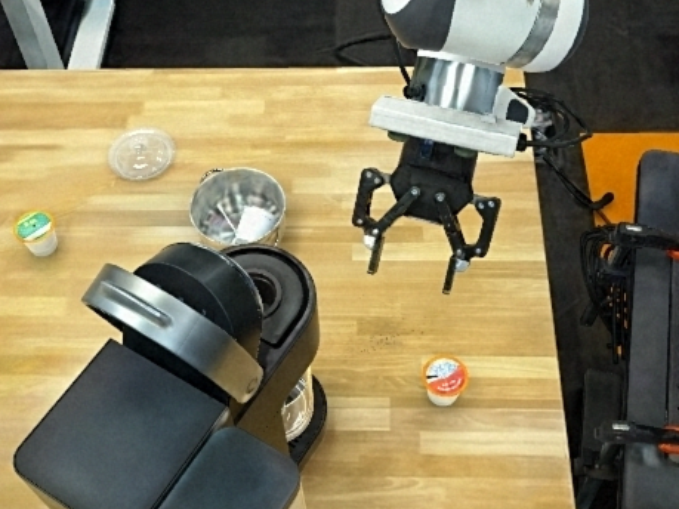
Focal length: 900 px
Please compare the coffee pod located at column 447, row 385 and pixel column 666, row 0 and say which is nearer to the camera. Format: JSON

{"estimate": "coffee pod located at column 447, row 385"}

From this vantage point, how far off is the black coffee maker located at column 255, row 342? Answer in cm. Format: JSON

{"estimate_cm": 70.7}

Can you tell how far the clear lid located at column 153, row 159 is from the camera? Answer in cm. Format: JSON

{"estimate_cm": 122.6}

